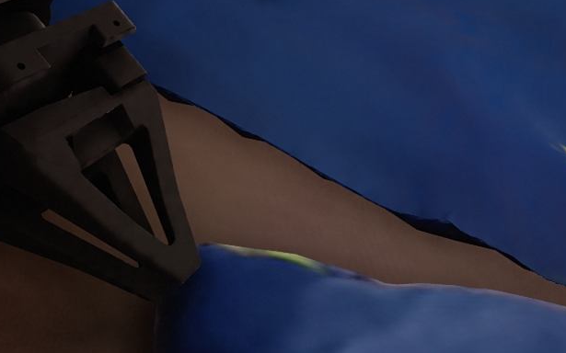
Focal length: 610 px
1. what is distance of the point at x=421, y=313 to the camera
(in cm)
Approximately 25.3 cm.
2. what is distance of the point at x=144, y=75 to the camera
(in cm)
Approximately 24.8 cm.
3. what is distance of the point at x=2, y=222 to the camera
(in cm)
Approximately 23.7 cm.
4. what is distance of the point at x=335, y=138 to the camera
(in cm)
Approximately 34.1 cm.
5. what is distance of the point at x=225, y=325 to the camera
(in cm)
Approximately 23.8 cm.
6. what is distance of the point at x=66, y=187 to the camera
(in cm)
Approximately 21.2 cm.
